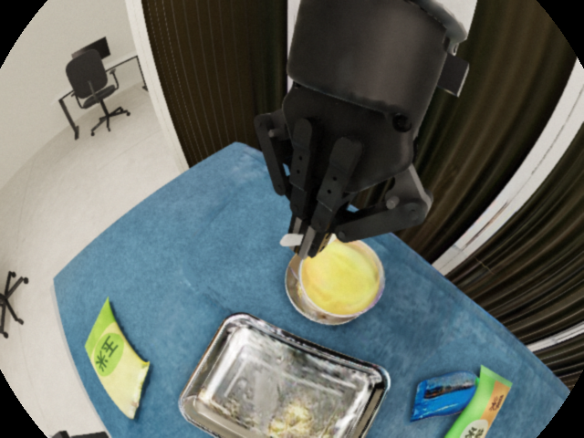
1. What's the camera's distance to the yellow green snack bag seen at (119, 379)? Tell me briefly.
Maybe 21 cm.
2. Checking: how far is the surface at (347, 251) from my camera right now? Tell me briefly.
33 cm, roughly.
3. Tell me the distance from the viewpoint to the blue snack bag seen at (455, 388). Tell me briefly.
The camera is 21 cm from the blue snack bag seen at (455, 388).
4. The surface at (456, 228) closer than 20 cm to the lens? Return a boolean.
False
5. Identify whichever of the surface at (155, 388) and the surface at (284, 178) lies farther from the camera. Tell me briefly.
That's the surface at (155, 388).
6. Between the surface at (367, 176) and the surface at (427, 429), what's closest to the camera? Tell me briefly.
The surface at (367, 176) is closer to the camera.
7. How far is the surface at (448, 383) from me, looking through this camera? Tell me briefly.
Somewhere near 21 cm.
